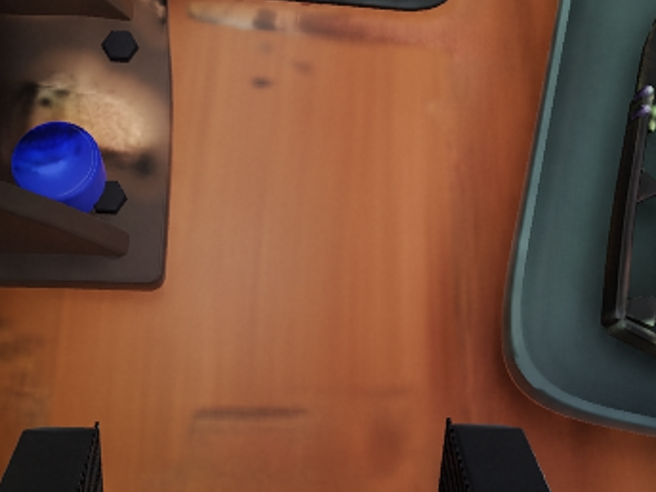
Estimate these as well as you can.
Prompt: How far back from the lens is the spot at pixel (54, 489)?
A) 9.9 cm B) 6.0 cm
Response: A) 9.9 cm

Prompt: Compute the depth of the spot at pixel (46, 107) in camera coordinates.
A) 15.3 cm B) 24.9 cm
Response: B) 24.9 cm

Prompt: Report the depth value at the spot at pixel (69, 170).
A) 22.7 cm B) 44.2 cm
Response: A) 22.7 cm

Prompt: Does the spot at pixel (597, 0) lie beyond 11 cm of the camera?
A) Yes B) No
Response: A) Yes

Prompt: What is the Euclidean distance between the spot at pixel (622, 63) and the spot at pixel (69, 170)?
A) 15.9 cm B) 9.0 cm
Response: A) 15.9 cm

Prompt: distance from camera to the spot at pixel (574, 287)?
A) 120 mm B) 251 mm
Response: B) 251 mm

